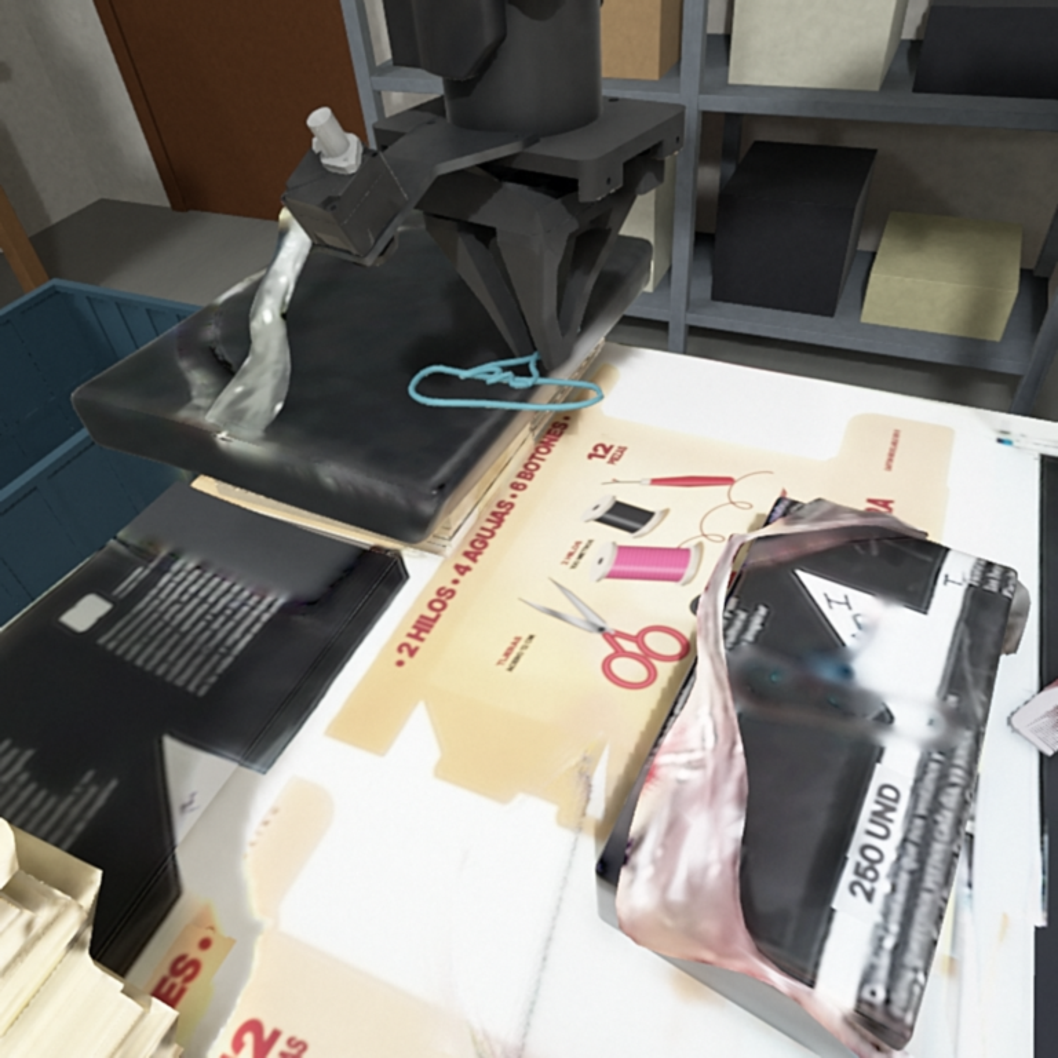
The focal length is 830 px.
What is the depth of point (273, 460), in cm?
40.1
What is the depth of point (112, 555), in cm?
47.9
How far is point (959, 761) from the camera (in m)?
0.306
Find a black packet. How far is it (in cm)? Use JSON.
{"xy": [784, 891], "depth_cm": 27.5}
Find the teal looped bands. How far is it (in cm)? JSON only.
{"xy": [525, 383], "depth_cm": 34.5}
